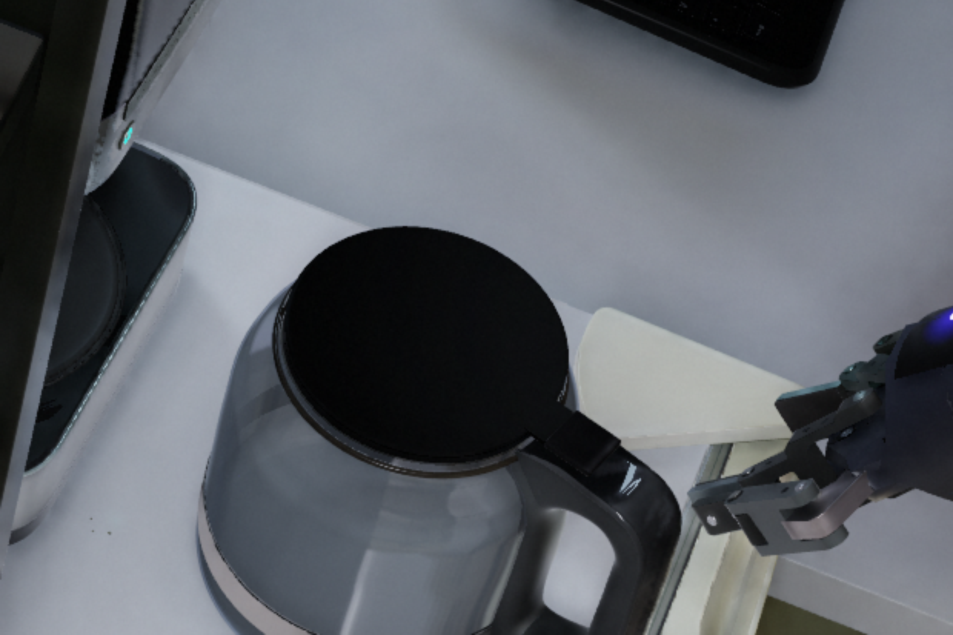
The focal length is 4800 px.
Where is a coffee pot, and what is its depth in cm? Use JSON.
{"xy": [426, 502], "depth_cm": 191.1}
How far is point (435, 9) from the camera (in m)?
2.448
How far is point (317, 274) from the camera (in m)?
1.939
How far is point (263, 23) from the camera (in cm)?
241.7
